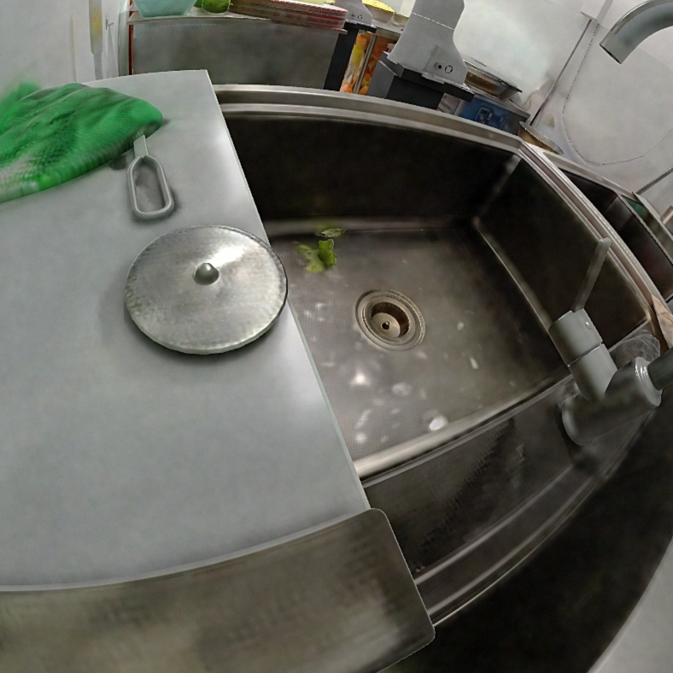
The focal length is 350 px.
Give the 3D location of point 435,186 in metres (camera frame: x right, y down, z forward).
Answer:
(0.200, -0.295, 0.622)

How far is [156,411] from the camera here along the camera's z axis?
137 millimetres

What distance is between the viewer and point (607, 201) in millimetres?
885

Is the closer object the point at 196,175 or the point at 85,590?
the point at 85,590

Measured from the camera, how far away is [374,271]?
57.5 cm

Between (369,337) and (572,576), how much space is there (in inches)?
16.36

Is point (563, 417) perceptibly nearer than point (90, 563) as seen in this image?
No

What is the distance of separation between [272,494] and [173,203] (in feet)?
0.618

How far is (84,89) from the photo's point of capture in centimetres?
22.8

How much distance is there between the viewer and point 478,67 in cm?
131.6

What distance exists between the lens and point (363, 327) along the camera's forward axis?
0.512 meters

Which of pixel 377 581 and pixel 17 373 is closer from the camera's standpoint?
pixel 377 581

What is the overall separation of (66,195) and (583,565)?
396 millimetres

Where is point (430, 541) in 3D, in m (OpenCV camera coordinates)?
(0.054, 0.115, 0.166)

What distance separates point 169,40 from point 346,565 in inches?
53.96

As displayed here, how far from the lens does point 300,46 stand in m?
0.968

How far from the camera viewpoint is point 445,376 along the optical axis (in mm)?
501
